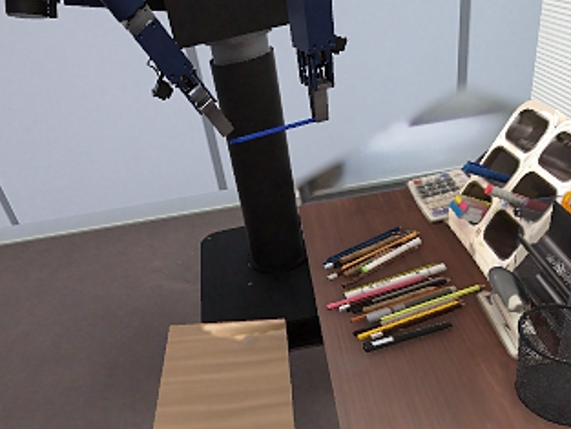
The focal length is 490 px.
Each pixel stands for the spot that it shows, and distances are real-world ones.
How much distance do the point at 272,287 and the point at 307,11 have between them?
82.0 cm

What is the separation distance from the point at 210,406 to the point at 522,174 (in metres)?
0.685

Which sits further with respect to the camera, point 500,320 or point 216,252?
point 216,252

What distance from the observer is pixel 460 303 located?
0.717m

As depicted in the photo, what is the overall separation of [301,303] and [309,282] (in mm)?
93

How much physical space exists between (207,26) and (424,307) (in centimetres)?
74.9

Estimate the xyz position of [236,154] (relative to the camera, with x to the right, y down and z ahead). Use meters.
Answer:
(-0.130, -0.154, 1.266)

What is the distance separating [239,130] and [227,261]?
459mm

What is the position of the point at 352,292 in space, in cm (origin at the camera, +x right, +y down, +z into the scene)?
(10.2, 12.2, 76.1)

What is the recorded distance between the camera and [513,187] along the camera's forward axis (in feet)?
2.498

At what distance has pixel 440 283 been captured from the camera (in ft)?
2.504

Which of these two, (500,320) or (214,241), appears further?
(214,241)

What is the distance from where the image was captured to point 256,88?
117.0 centimetres

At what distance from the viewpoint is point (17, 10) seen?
965 millimetres

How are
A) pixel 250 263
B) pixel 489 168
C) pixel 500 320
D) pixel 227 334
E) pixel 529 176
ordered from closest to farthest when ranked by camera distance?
pixel 500 320, pixel 529 176, pixel 489 168, pixel 227 334, pixel 250 263

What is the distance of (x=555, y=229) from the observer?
65.8 centimetres

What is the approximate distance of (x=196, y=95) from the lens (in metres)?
0.759

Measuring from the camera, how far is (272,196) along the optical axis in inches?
51.52

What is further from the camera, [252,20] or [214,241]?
[214,241]

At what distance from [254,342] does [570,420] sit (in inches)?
25.98

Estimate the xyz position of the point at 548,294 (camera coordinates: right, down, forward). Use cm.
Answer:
(34.1, 10.7, 67.7)

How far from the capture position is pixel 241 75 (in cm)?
115.0

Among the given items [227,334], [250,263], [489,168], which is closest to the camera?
[489,168]
